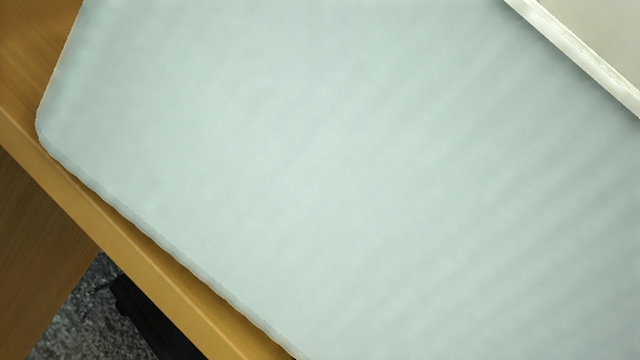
> the depth at point (x=494, y=349)? A rough figure will do.
24 centimeters
> Report the depth value at point (x=338, y=15). A rough figure will do.
21 centimeters
> From where the camera is, is point (x=244, y=188) the more distant one compared to point (x=596, y=214)?
Yes
> What's the camera's distance to point (x=403, y=31)? A rough figure will do.
20 centimeters
> what depth is point (x=116, y=161) at
A rough figure will do.
26 centimeters
> From this vantage point, how far off is point (x=431, y=1)? A rough figure will do.
19 centimeters
